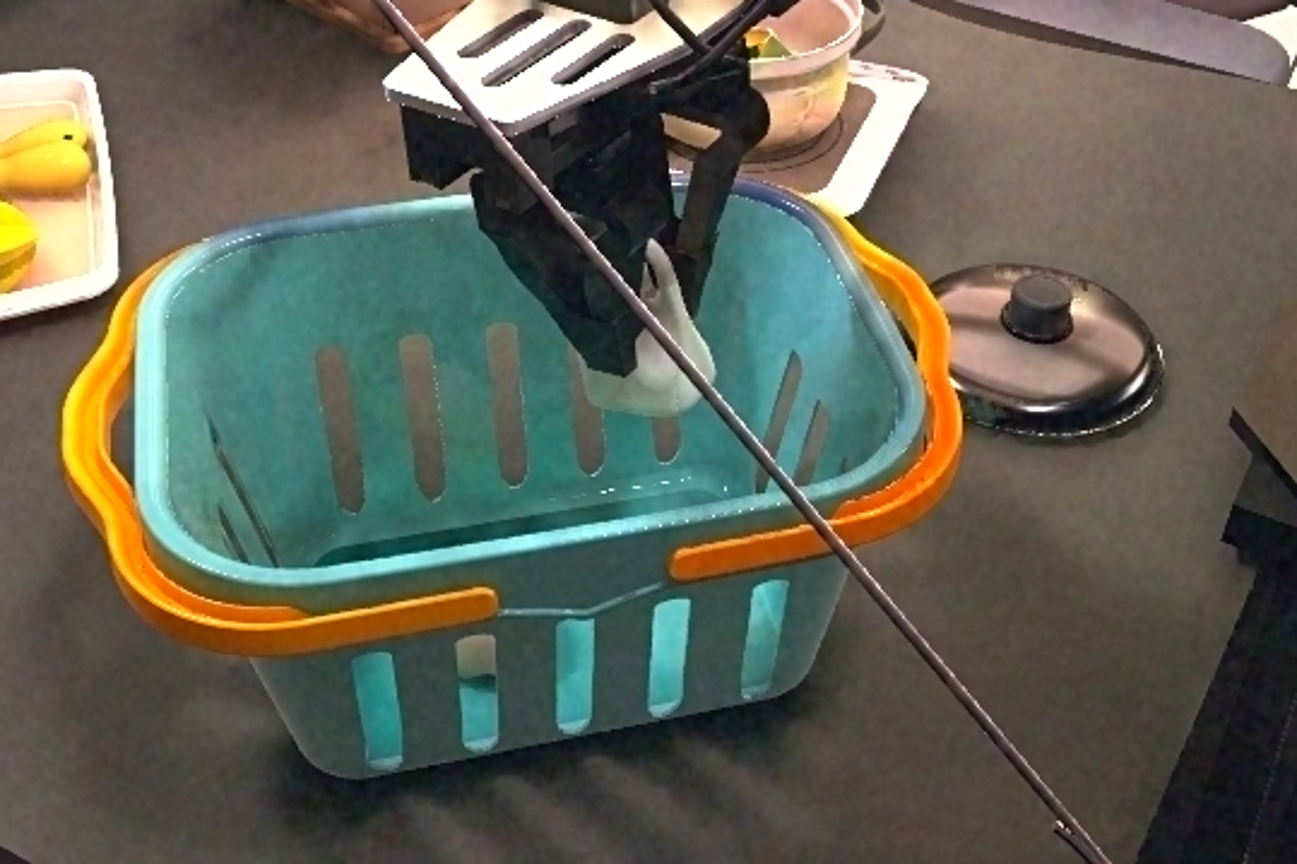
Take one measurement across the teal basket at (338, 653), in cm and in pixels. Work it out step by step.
True span ≈ 23.0 cm
Edges: (148, 269), (667, 719)
Span in pixels = sqrt((667 - 148)^2 + (719 - 269)^2) = 687 px
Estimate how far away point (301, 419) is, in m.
0.578
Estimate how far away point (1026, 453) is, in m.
0.661
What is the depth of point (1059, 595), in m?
0.599
